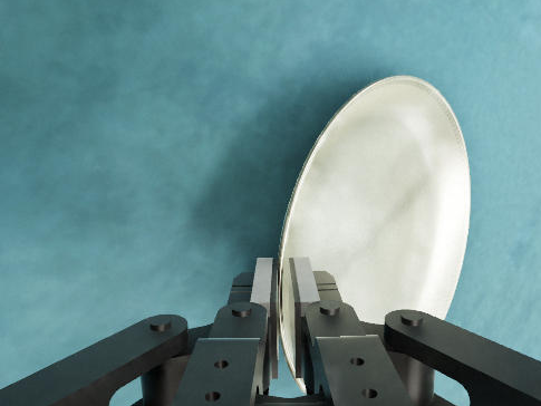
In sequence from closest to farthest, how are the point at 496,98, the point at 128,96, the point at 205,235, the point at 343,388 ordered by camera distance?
1. the point at 343,388
2. the point at 128,96
3. the point at 205,235
4. the point at 496,98

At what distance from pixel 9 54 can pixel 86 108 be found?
0.088 feet

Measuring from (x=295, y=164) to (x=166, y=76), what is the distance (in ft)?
0.205

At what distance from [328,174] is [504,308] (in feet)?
0.564

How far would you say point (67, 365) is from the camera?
0.307 ft

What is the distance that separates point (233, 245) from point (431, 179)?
4.08 inches

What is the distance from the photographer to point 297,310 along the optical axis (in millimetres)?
121

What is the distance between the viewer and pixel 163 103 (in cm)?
17.2

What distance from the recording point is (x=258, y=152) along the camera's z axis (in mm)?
191

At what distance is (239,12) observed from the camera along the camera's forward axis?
0.176m

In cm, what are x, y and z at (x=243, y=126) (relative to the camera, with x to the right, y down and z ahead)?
(-1.0, -3.0, 18.6)

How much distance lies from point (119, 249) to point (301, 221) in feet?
0.223

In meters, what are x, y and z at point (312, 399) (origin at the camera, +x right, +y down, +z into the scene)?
(0.008, 0.035, 0.084)

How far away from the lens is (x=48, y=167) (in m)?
0.161

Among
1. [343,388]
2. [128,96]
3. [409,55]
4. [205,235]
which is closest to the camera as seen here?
[343,388]

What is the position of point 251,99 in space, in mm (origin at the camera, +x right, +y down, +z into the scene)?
(-7, -40, 185)

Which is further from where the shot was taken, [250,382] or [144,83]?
[144,83]

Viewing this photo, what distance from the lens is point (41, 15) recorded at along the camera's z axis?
0.493 ft

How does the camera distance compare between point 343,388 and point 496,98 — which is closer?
point 343,388

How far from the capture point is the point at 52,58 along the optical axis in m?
0.154

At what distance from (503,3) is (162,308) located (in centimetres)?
21.0

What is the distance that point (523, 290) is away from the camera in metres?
0.285

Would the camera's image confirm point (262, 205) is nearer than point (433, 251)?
Yes
